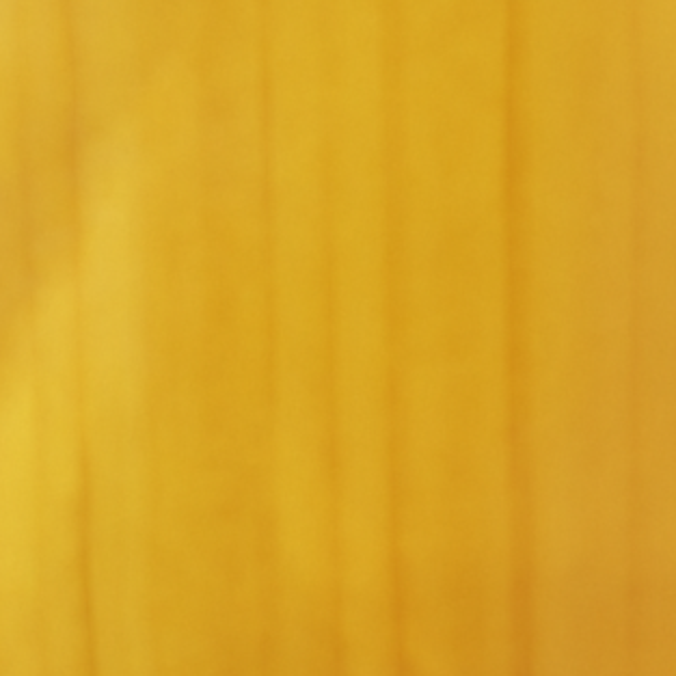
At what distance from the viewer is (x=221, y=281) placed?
57mm

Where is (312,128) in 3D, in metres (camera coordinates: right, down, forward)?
(-0.001, -0.007, 0.056)

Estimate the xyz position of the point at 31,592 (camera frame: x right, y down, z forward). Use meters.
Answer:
(-0.011, 0.009, 0.058)

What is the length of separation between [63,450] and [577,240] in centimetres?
1.9

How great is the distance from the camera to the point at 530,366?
5.8 cm

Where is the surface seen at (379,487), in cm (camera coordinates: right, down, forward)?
(0.1, 0.5, 5.8)

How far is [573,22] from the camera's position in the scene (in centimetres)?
5.6

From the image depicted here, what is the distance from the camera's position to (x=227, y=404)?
2.25 inches

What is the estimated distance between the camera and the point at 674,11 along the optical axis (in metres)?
0.057

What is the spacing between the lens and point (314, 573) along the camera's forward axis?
58 millimetres

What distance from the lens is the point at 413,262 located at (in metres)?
0.057

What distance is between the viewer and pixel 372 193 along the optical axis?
0.185ft

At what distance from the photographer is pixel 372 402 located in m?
0.057
